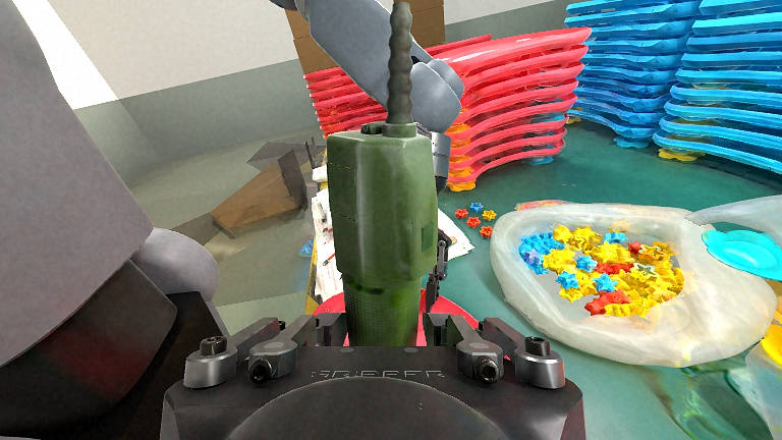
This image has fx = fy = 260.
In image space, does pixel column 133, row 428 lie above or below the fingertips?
Below.
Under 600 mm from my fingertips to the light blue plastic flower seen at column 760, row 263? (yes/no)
Yes.
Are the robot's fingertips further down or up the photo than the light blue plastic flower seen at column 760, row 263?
Down.
